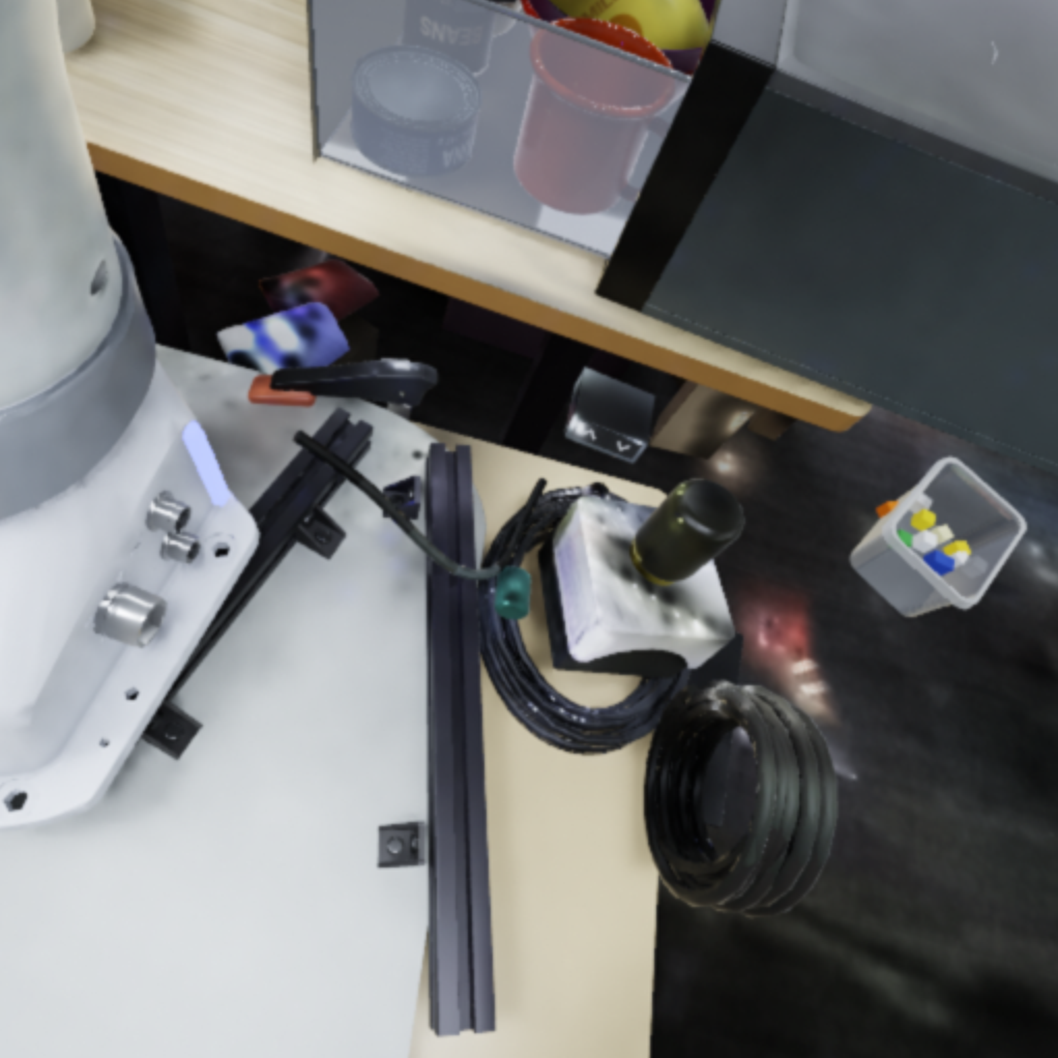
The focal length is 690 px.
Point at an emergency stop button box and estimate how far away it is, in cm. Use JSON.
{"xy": [659, 576], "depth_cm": 32.6}
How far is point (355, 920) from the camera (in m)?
0.321
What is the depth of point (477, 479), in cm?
45.5
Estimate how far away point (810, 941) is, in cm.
116.0
